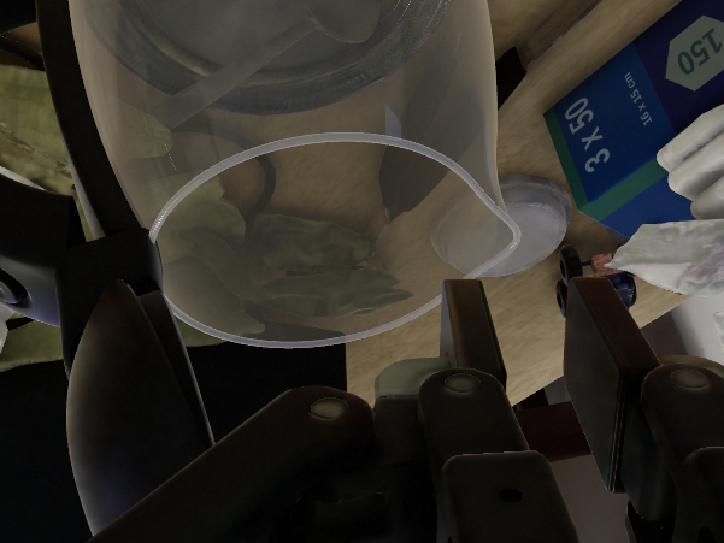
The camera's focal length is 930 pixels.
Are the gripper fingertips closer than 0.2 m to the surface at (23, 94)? No
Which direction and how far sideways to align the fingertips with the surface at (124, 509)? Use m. It's 0.081 m to the left.
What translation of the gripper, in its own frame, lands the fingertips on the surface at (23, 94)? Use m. In the end effector's own frame, reaching the surface at (23, 94) takes a move of 0.182 m to the left, 0.015 m down and 0.272 m forward.
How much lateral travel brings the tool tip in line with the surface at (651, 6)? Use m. Roughly 0.119 m to the right.
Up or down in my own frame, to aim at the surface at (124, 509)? Down, in the image.
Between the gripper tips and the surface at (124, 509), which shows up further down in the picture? The surface at (124, 509) is further down in the picture.
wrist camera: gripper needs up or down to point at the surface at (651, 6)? It has to go up to point at the surface at (651, 6).
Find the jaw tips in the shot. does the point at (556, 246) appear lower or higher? In the shot, the point at (556, 246) appears higher than the jaw tips.
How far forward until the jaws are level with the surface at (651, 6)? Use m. 0.333 m from the fingertips.
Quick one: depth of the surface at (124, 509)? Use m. Around 0.201 m.
